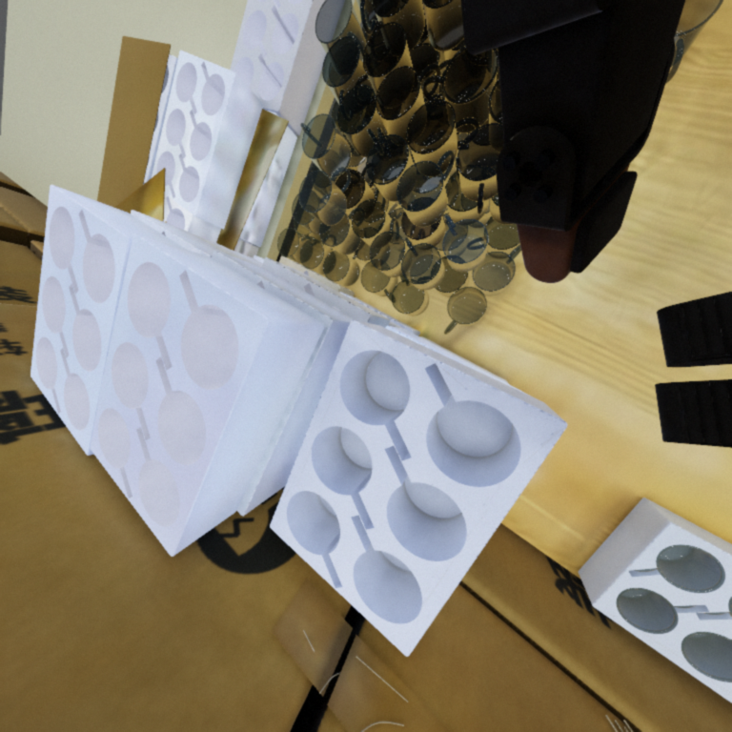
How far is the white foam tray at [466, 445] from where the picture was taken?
0.213 m, roughly.

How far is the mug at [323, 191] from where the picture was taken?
0.393 m, roughly.

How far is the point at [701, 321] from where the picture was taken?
0.092 m, roughly.

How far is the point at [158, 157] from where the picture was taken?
0.478 m, roughly.

